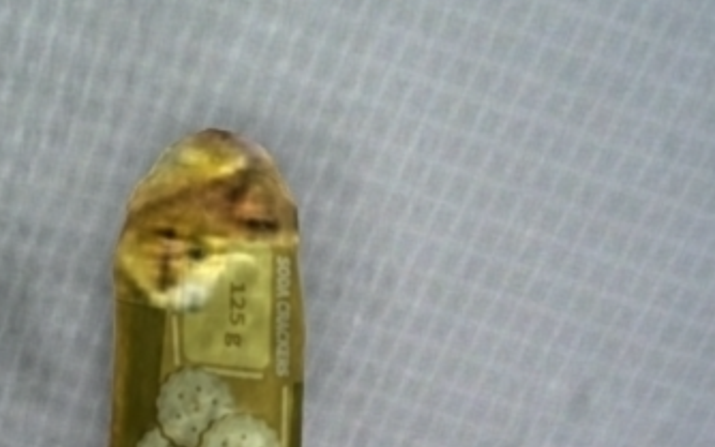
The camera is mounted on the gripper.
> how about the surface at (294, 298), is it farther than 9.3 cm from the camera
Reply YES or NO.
YES
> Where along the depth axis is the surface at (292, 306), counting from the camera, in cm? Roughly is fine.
Approximately 14 cm.
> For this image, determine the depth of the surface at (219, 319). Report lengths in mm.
Its depth is about 128 mm.
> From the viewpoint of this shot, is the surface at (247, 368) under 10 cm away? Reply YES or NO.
NO
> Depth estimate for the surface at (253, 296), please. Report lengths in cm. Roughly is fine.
The depth is 13 cm.
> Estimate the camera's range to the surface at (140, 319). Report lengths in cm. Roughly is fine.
About 12 cm.
